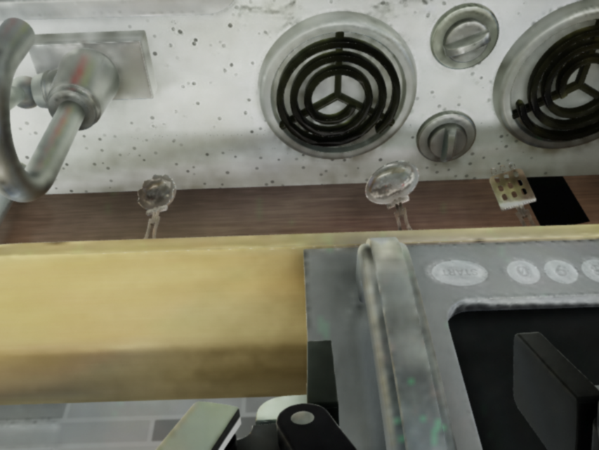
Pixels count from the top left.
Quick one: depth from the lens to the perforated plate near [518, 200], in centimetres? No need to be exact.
Roughly 45 centimetres.
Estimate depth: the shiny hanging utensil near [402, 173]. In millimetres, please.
Roughly 463 millimetres.
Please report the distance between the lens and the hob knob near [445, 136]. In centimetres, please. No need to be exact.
Roughly 50 centimetres.
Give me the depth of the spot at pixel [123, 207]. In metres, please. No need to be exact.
Roughly 0.54 metres.
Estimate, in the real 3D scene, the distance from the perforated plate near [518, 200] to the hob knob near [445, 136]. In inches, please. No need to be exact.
Roughly 4 inches.
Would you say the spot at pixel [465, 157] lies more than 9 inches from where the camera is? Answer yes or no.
Yes.
